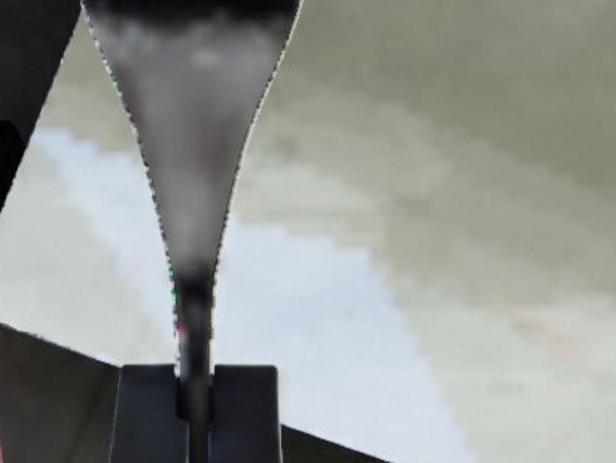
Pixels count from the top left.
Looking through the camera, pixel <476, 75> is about 12 inches away.
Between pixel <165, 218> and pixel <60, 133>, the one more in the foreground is pixel <165, 218>.
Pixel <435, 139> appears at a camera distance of 13 inches.
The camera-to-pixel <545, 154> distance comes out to 13 inches.
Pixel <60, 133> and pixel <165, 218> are 8 inches apart.
